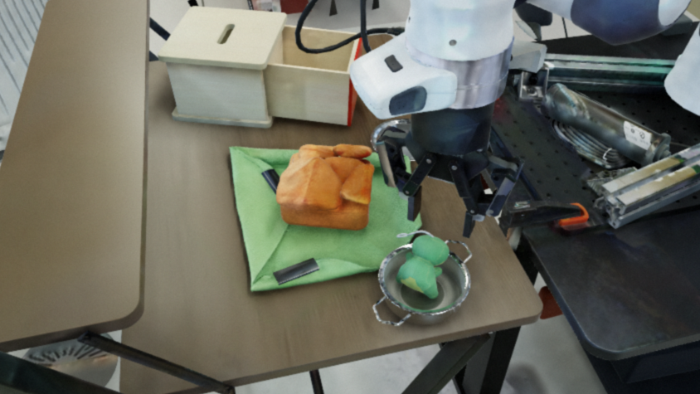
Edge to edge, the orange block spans eleven centimetres.
